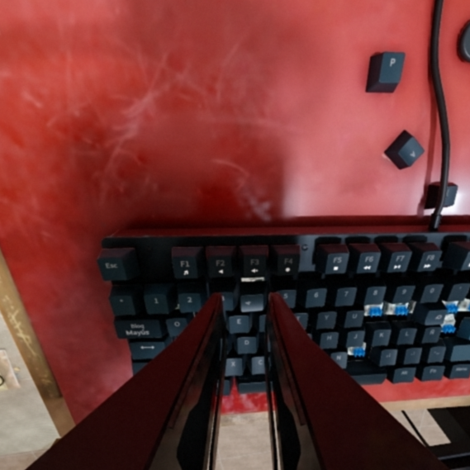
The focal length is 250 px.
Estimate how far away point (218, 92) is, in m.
0.145
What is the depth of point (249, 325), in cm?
16.6
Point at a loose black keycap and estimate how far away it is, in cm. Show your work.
Location: (405, 145)
Edges: (394, 140), (414, 161)
Size in the image = √((414 − 394)² + (161 − 140)²) = 29 px
Real size ≈ 1.9 cm
Depth = focal length × real size ÷ size in the image = 250 × 1.9 ÷ 29 = 16.4 cm
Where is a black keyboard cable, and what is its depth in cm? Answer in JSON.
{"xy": [436, 29], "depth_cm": 14.0}
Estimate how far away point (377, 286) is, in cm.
15.8
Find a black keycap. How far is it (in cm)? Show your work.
Location: (380, 82)
Edges: (368, 69), (401, 74)
Size in the image = √((401 − 368)² + (74 − 69)²) = 33 px
Real size ≈ 1.8 cm
Depth = focal length × real size ÷ size in the image = 250 × 1.8 ÷ 33 = 13.6 cm
